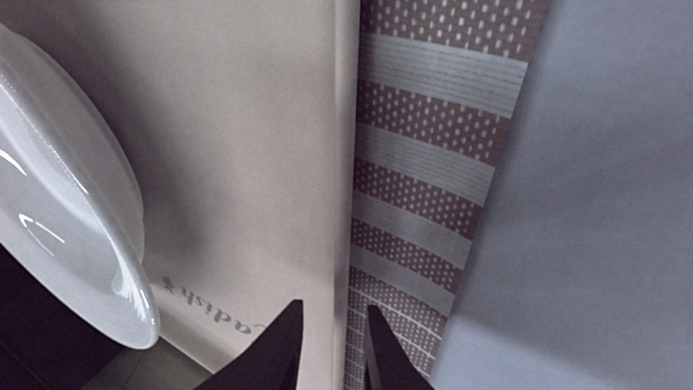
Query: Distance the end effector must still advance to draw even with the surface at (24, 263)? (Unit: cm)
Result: 10.5
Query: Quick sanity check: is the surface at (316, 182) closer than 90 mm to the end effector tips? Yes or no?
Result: Yes.
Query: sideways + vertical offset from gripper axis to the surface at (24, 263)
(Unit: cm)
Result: left by 20.7 and down by 6.3
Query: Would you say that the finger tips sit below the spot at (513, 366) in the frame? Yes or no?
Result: No.
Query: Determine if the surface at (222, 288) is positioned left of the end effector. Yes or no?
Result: Yes.
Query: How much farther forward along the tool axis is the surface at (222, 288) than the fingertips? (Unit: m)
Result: 0.061
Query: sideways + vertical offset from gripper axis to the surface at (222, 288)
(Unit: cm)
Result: left by 6.1 and down by 4.2
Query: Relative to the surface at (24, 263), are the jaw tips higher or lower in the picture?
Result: Lower.
